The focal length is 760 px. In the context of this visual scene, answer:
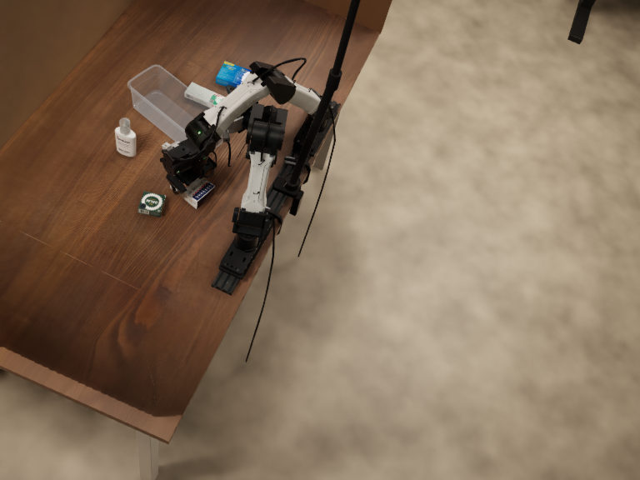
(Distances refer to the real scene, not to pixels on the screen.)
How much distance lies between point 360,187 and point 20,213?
1.569 metres

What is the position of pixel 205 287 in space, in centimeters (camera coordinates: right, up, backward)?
(-31.4, -13.2, -208.5)

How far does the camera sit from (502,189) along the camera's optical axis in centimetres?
343.3

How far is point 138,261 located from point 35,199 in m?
0.349

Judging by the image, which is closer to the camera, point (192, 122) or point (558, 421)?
point (192, 122)

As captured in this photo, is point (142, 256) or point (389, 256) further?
point (389, 256)

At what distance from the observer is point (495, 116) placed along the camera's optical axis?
366.7 cm

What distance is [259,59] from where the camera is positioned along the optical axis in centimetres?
256.8

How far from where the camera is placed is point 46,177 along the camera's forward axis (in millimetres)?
2177

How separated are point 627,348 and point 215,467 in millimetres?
1732

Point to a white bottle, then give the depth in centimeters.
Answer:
(124, 146), 222.5 centimeters

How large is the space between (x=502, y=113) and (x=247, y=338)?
5.713 feet

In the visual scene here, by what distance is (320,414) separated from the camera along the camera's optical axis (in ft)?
8.954

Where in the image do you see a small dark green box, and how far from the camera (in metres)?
(151, 204), 2.161 metres

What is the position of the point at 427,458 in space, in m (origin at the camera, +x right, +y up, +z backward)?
(0.386, -0.782, -2.715)

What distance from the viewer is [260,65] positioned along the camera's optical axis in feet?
6.541

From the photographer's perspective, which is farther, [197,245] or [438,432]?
[438,432]

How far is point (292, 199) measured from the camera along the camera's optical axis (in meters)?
2.291

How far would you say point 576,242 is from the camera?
10.986ft
